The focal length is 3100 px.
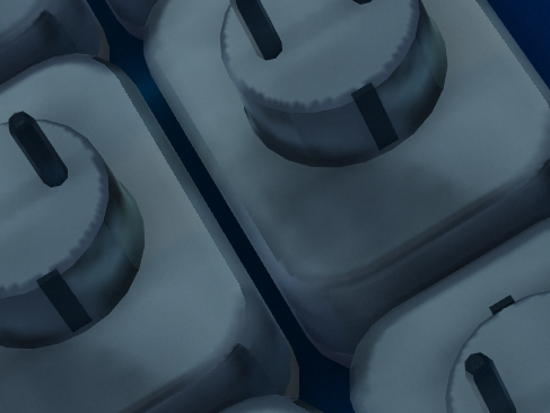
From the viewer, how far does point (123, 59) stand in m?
0.606

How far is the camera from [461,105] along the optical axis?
1.777 ft

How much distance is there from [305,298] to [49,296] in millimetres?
44

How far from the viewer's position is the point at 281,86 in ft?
1.746

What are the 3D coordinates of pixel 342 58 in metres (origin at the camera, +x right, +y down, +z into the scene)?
(0.012, -0.025, 0.532)

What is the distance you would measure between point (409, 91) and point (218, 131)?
3.8 centimetres

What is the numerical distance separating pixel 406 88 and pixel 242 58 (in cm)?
2.9

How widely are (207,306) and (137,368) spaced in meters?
0.016

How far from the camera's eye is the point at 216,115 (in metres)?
0.556

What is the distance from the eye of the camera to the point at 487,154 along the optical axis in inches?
21.07

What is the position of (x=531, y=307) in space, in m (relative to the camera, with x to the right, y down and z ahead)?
(0.041, 0.016, 0.496)

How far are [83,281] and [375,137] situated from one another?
5.6cm

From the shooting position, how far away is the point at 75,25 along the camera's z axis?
0.587 meters

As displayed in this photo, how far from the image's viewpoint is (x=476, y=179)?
0.533 metres

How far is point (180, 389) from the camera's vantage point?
20.85 inches

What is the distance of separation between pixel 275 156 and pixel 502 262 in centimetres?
4.9

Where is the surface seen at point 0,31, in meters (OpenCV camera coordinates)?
(-0.051, -0.033, 0.579)

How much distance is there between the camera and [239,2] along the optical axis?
0.522 metres
